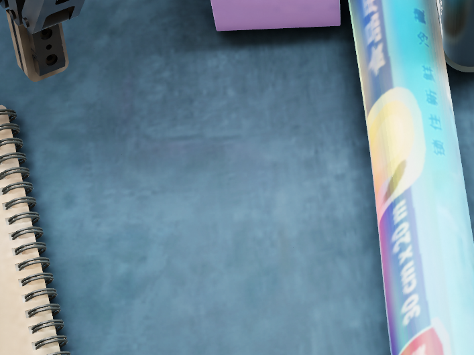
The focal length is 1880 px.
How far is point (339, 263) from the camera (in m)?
0.943
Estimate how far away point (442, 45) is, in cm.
96.3
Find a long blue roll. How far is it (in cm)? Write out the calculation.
Pixel: (432, 252)
Edges: (372, 173), (461, 160)
Apparent size = √((461 - 372)² + (173 - 160)²) = 90 px
Real size ≈ 4.5 cm
Depth = focal length × real size / apparent size = 1880 × 4.5 / 90 = 94.0 cm
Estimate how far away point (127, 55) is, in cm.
99.3
